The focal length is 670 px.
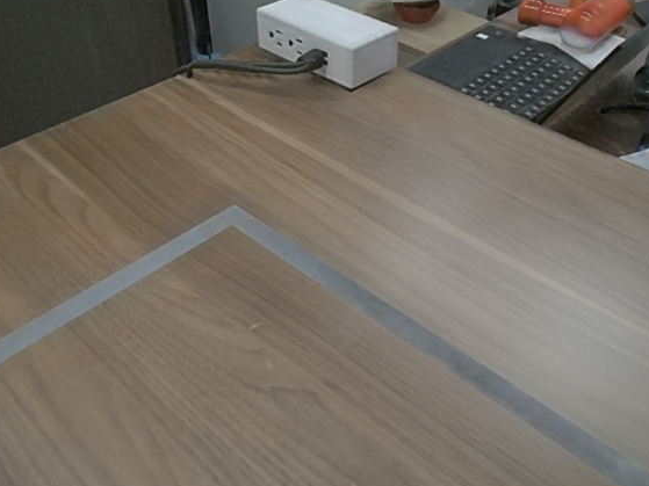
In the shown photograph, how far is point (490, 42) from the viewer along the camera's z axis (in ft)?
3.153

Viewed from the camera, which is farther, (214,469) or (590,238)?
(590,238)

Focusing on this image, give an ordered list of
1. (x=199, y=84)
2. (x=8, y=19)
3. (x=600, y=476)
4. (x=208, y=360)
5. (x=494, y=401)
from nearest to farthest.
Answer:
(x=600, y=476) < (x=494, y=401) < (x=208, y=360) < (x=199, y=84) < (x=8, y=19)

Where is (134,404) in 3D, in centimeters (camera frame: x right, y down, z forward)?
(-10.9, 9.2, 38.8)

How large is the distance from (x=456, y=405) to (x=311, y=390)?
0.275 ft

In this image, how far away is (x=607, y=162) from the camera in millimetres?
558

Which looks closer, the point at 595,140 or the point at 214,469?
the point at 214,469

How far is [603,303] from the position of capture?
1.443 ft

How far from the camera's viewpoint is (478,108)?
0.628m

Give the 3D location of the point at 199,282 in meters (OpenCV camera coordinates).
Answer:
(-0.086, 0.027, 0.460)

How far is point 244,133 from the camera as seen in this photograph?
59.9 centimetres

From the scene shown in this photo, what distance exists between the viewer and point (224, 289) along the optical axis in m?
0.455

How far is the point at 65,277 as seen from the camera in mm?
466

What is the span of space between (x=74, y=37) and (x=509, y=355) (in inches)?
67.68

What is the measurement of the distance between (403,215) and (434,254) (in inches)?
1.91

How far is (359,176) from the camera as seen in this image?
0.549m

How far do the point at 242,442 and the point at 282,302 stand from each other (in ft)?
0.344

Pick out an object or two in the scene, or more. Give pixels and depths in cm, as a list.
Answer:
- orange-red toy (601, 5): 91.9 cm
- white power outlet box (350, 44): 62.5 cm
- laptop (519, 60): 91.4 cm
